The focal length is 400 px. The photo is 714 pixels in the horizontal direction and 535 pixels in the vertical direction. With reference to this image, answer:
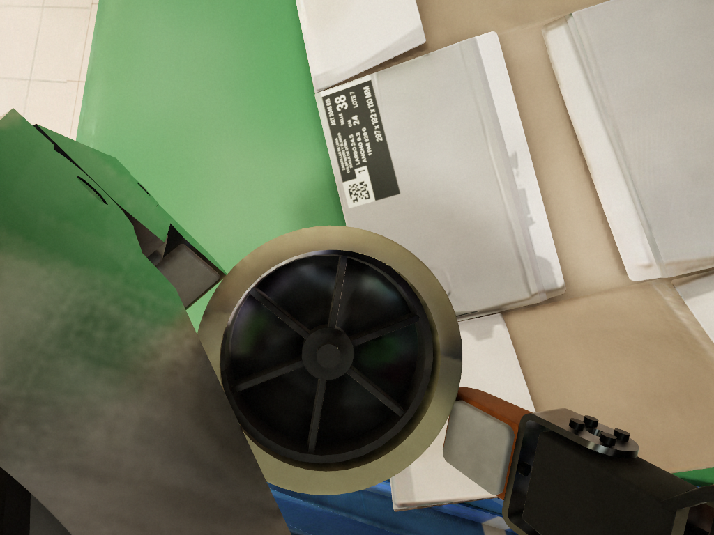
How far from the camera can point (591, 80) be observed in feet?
0.894

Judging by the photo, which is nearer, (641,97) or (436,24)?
(641,97)

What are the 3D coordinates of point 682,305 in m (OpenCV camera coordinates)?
(0.209, 0.024, 0.258)

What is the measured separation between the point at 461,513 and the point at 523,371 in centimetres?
10.1

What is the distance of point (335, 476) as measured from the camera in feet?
0.447

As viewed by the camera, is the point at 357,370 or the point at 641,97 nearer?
the point at 357,370

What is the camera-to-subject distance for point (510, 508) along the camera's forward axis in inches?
4.92

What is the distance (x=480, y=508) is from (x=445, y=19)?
33.0cm

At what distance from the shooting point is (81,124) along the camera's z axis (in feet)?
1.157

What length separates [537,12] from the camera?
0.288m

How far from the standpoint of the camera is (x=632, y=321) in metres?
0.260

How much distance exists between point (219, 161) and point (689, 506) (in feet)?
1.098

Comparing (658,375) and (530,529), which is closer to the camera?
(530,529)

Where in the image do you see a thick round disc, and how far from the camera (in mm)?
(353,374), 140 mm

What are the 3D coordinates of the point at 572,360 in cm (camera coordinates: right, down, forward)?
(13.6, 5.9, 25.4)

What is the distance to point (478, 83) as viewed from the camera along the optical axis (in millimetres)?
284

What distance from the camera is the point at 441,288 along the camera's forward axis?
0.142m

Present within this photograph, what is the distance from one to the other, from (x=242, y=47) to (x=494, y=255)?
26.3cm
